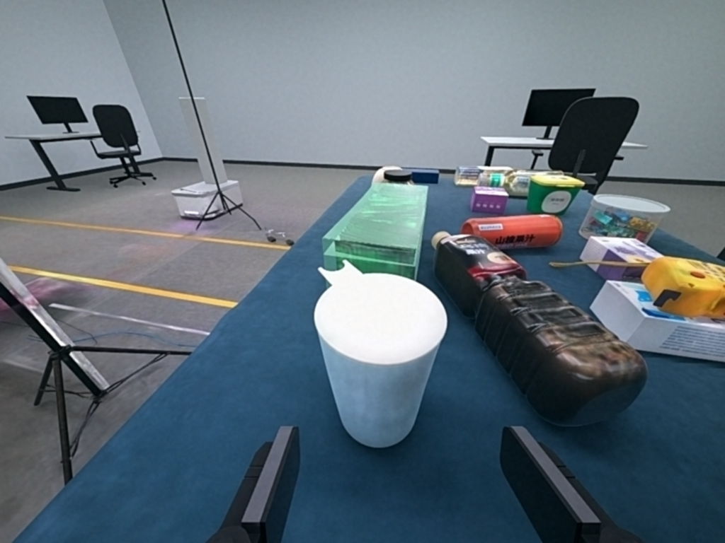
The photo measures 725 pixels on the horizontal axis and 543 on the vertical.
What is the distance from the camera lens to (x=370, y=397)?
146 mm

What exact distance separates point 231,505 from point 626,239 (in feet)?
1.815

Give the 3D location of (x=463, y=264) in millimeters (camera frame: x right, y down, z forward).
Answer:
(113, -8, 290)

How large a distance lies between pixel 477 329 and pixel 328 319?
185mm

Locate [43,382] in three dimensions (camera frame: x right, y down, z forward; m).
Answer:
(-1.166, 0.405, 0.944)

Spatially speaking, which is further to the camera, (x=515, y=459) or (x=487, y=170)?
(x=487, y=170)

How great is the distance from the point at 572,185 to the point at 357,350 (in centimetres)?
64.4

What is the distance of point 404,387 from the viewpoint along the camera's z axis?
0.470ft

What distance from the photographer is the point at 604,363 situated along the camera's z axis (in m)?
0.169

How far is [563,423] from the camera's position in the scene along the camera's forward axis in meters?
0.186

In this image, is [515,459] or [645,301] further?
[645,301]

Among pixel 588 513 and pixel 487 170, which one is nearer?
pixel 588 513

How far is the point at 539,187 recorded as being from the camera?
567 millimetres

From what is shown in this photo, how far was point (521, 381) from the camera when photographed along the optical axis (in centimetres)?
21.2

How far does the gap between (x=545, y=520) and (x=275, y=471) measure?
89mm

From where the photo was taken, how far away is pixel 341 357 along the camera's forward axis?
0.134m

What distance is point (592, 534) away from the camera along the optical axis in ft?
0.234
